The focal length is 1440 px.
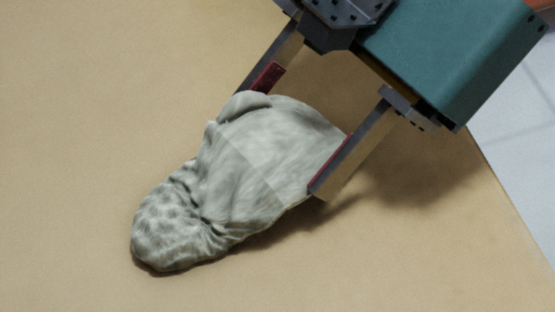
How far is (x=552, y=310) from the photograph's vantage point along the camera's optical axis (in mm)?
780

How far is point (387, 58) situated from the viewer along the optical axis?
0.795 meters

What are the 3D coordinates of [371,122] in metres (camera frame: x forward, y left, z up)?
(0.804, -0.052, 0.019)

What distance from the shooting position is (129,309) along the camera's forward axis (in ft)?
2.669

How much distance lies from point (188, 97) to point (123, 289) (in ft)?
0.507

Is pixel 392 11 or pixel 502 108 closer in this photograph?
pixel 392 11

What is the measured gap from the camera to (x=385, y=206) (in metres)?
0.843

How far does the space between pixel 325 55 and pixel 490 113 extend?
105.6cm

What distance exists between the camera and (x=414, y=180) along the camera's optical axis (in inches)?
33.64

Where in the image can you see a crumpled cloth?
(196,224)

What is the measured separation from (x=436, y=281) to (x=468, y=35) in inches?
5.45

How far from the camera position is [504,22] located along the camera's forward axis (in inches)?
30.16

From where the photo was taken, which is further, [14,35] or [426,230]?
[14,35]

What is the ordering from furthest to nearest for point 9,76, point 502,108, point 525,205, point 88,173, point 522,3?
1. point 502,108
2. point 525,205
3. point 9,76
4. point 88,173
5. point 522,3

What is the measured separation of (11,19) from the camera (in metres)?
0.995

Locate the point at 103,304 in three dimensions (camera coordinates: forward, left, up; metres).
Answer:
(0.818, 0.098, -0.084)

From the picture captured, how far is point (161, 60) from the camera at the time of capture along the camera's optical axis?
95.0cm

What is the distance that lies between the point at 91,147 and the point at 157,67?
7.8 centimetres
